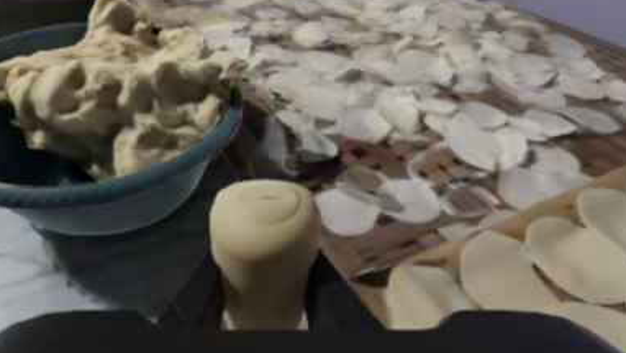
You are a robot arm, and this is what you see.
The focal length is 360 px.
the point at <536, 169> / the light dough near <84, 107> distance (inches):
15
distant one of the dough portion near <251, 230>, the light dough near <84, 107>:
light dough
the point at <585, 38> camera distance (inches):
23
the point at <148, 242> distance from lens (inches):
10
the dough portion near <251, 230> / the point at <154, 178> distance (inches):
5
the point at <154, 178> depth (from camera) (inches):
8
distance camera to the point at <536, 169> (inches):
14
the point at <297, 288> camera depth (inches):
5
